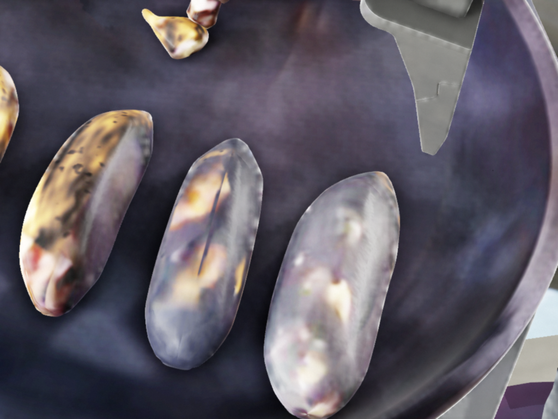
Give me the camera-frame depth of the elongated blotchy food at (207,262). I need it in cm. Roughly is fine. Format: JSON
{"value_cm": 46}
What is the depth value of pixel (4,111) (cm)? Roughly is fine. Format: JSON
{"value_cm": 49}
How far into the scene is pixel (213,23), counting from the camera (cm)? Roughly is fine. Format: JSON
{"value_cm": 54}
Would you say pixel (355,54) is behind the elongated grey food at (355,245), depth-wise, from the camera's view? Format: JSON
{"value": true}
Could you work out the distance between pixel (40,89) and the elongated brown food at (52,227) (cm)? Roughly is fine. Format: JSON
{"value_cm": 8}
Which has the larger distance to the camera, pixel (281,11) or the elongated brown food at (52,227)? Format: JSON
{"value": "pixel (281,11)"}
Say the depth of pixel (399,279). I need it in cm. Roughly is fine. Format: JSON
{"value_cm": 50}
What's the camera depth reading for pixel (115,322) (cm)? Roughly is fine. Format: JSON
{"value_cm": 47}
